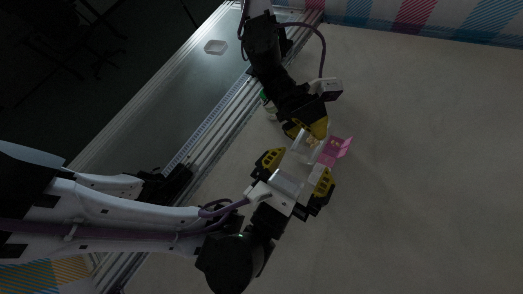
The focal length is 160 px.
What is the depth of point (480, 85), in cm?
41.5
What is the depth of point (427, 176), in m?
0.37
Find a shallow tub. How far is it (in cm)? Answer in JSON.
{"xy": [217, 50], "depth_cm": 76.4}
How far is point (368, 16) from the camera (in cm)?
61.6
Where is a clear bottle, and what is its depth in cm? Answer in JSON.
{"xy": [309, 148], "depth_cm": 28.0}
